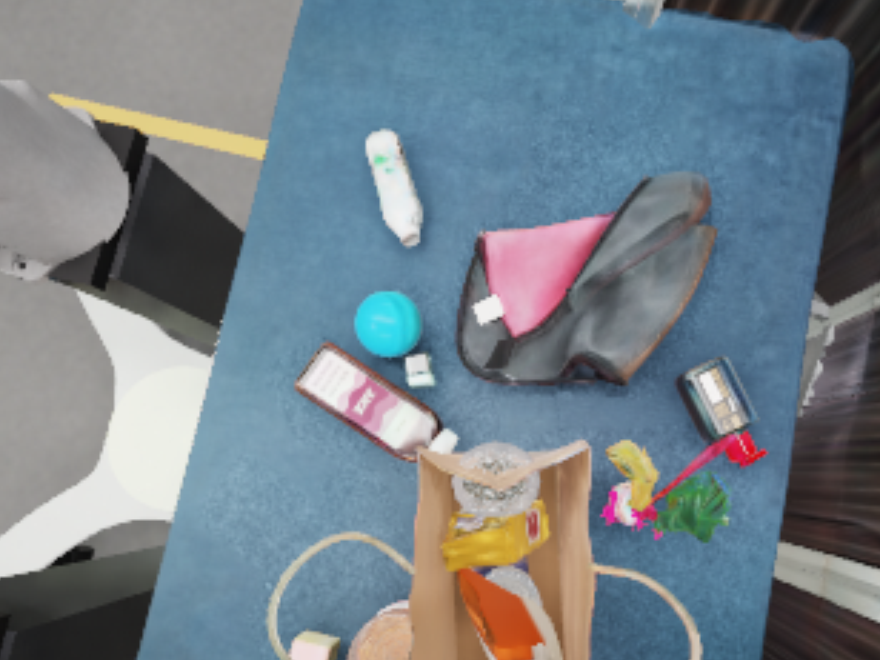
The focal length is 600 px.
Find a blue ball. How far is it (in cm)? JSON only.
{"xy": [398, 324], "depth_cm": 55.0}
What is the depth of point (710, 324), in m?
0.61
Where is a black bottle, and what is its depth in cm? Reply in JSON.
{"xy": [712, 421], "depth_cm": 56.3}
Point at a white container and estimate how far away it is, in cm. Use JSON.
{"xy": [390, 147], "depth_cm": 60.0}
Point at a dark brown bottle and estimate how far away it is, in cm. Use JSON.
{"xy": [364, 390], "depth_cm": 55.9}
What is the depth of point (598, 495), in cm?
59.0
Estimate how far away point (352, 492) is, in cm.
59.3
